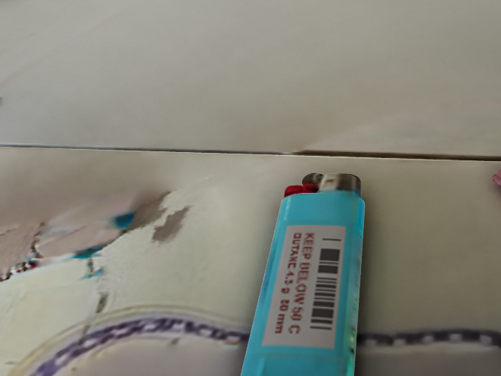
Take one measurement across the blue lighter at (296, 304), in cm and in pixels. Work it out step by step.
True size ≈ 2.6 cm
Edge pixels: (257, 302), (358, 309)
Size in the image = √((358 − 257)² + (309 − 302)²) = 101 px
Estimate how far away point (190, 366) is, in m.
0.129
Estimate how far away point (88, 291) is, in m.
0.145
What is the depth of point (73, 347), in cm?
13.3
